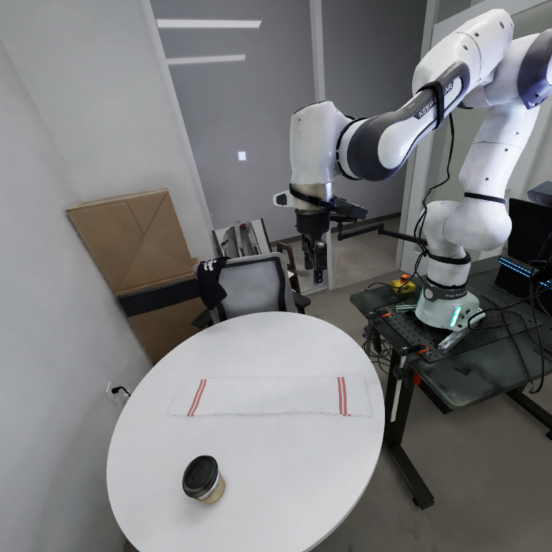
Between the white towel near (190, 400) and the tall cardboard box near (148, 226), the one closer to the camera is the white towel.
The camera sees the point at (426, 396) at a depth of 143 cm.
The camera sees the point at (456, 477) at a depth of 104 cm.
In camera coordinates, the point at (135, 142) has a depth of 175 cm.
The z-distance from the camera to the point at (465, 536) is 87 cm.
The photo places the point at (532, 340) at a depth of 68 cm.
The photo places the point at (170, 123) at a depth of 176 cm.
The depth of the point at (522, 46) is 46 cm.
